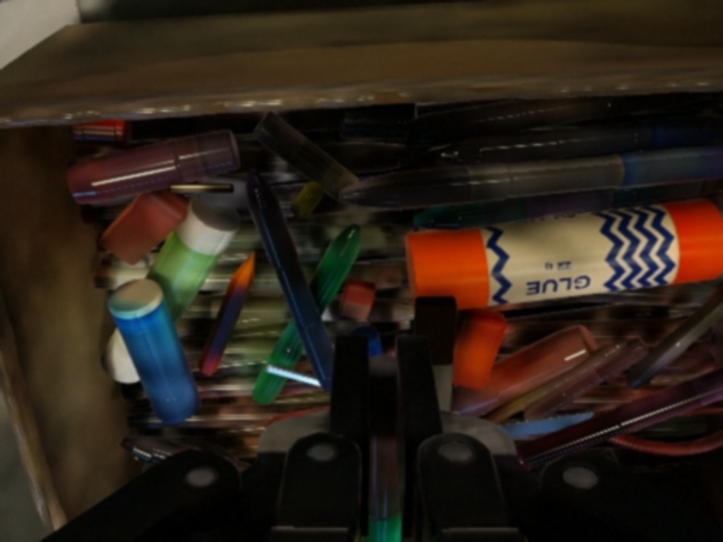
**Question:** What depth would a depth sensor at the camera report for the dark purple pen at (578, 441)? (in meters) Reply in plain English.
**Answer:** The dark purple pen at (578, 441) has a depth from the camera of 0.271 m.

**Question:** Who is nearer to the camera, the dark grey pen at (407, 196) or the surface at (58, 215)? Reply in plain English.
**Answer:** In the depth comparison of the dark grey pen at (407, 196) and the surface at (58, 215), the closer one is the dark grey pen at (407, 196).

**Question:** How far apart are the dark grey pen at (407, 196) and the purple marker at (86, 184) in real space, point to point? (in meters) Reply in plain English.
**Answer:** The purple marker at (86, 184) lies at a distance from the dark grey pen at (407, 196) of about 0.088 m.

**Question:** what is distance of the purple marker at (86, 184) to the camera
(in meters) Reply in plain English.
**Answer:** From the lens, the purple marker at (86, 184) is about 0.225 m away.

